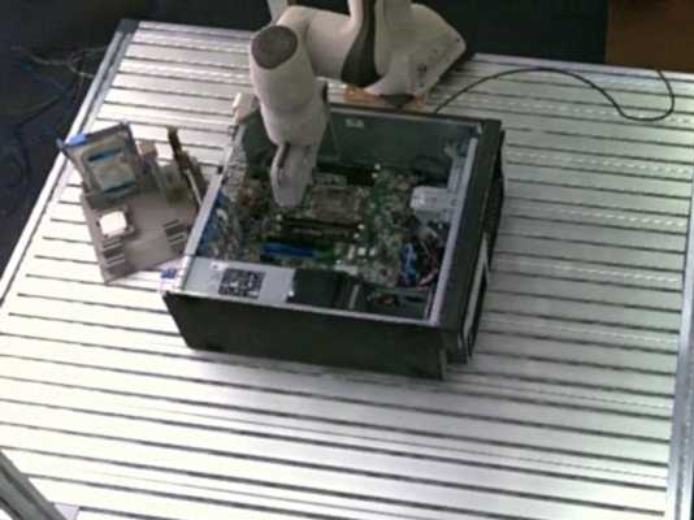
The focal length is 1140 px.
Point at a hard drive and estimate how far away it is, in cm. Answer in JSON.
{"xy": [116, 144], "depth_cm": 194.7}
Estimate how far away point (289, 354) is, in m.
1.839
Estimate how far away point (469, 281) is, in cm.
174.6
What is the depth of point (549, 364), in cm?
184.9
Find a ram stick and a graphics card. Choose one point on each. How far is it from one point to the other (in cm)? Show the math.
Ram stick: pixel (346, 234), depth: about 194.5 cm
Graphics card: pixel (179, 157), depth: about 203.8 cm
Gap across the image: about 34.2 cm
Depth gap = 203.8 - 194.5 = 9.3 cm
Distance = sqrt(gap across the image^2 + depth gap^2) = sqrt(34.2^2 + 9.3^2) = 35.4 cm
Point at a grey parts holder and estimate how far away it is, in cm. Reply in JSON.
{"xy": [150, 233], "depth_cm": 200.4}
